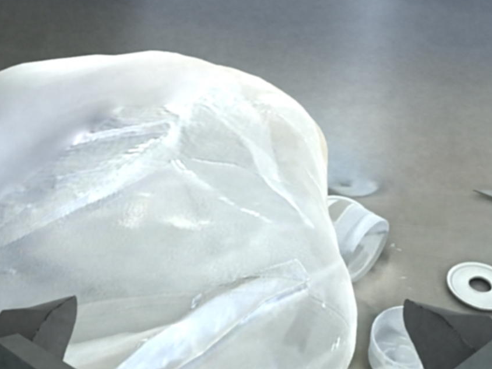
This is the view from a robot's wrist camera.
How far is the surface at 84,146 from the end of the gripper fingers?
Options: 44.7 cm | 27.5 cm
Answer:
27.5 cm
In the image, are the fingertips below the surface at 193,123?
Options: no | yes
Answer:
yes
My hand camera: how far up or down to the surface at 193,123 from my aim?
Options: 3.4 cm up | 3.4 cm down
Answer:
3.4 cm up
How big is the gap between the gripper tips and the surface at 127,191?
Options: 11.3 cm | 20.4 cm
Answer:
20.4 cm
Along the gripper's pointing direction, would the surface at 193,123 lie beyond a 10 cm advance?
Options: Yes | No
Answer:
Yes
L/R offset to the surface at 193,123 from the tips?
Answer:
2.0 cm to the left
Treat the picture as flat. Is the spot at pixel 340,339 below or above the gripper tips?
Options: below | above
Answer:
below
